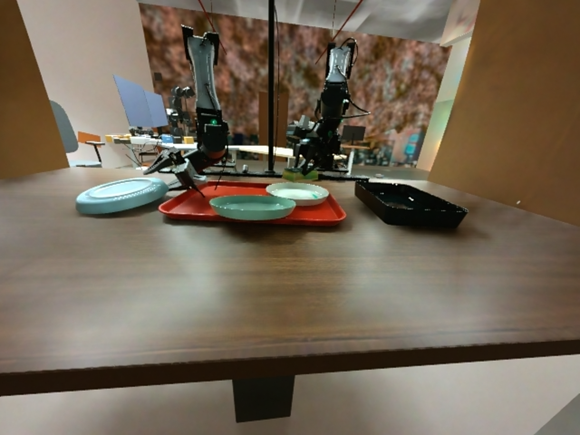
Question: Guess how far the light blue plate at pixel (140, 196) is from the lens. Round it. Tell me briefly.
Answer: Somewhere near 17 inches.

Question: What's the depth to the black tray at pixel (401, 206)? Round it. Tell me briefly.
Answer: The black tray at pixel (401, 206) sits about 22 inches away.

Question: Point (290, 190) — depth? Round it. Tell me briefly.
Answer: Roughly 25 inches.

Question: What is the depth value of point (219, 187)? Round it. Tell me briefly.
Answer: 26 inches, roughly.

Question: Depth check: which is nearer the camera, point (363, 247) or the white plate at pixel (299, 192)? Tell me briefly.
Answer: Point (363, 247) is in front.

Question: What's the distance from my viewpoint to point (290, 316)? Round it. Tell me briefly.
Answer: Point (290, 316) sits about 8 inches away.

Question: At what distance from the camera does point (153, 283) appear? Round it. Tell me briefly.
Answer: I'd say 9 inches.

